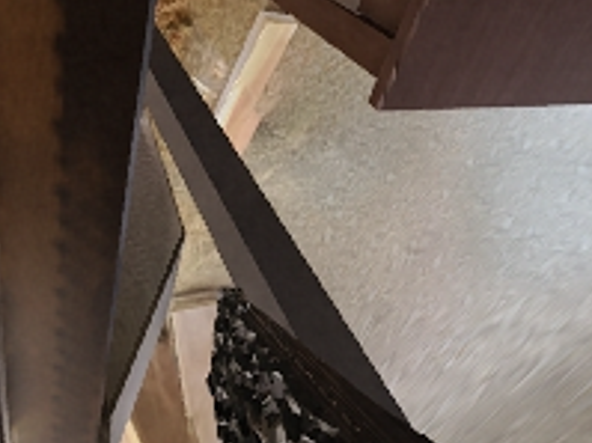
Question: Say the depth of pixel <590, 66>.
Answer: approx. 654 millimeters

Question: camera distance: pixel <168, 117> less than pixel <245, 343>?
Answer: no

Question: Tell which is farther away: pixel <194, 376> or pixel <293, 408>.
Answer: pixel <194, 376>

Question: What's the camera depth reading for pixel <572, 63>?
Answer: approx. 640 millimeters

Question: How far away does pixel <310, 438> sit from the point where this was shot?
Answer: approx. 69 millimeters

